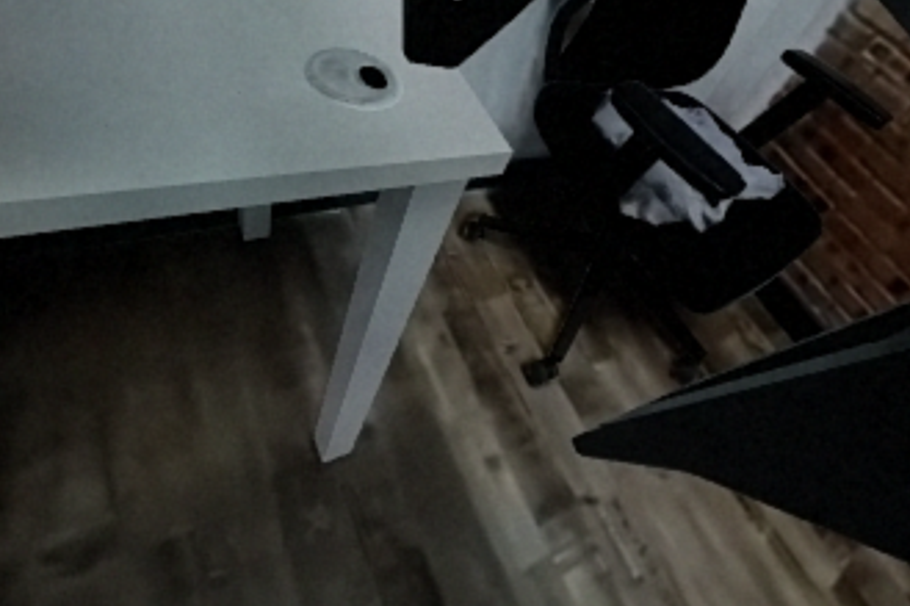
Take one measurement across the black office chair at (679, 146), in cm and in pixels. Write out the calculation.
True size ≈ 67.6 cm
Edges: (549, 30), (801, 254)
Size in pixels = √((801 − 549)² + (254 − 30)²) = 337 px
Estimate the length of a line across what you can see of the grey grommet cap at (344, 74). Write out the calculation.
True size ≈ 5.9 cm
Edges: (313, 64), (395, 91)
Size in pixels = √((395 − 313)² + (91 − 64)²) = 86 px
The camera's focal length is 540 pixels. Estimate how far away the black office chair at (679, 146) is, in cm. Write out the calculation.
Distance from the camera = focal length × true size / size in pixels = 540 × 67.6 / 337 = 108.3 cm
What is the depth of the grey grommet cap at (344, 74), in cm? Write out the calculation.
Distance from the camera = focal length × true size / size in pixels = 540 × 5.9 / 86 = 37.0 cm
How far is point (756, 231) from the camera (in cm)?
105.0
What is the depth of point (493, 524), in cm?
96.2
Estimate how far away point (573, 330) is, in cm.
116.4
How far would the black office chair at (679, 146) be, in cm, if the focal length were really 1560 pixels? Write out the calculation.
Distance from the camera = focal length × true size / size in pixels = 1560 × 67.6 / 337 = 312.9 cm
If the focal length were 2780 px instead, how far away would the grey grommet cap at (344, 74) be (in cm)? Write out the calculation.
Distance from the camera = focal length × true size / size in pixels = 2780 × 5.9 / 86 = 190.7 cm
